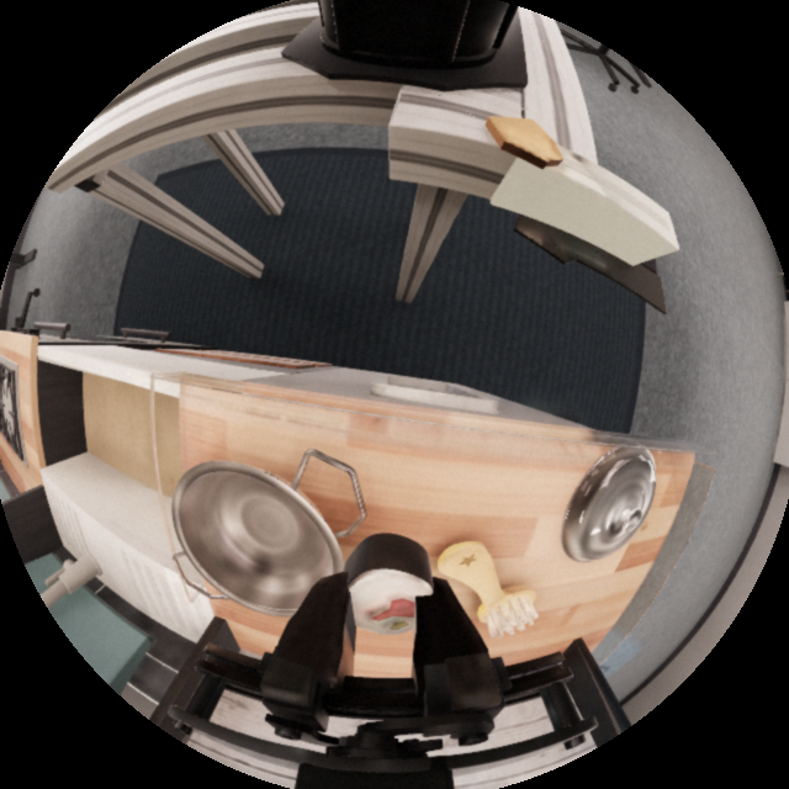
> How far off is the silver pot at 289,547 from the hand's fingertips? (Unit: centimeters)
~8.1 centimetres
> Which one is the hand closer to, the yellow brush or the silver pot lid?
the yellow brush
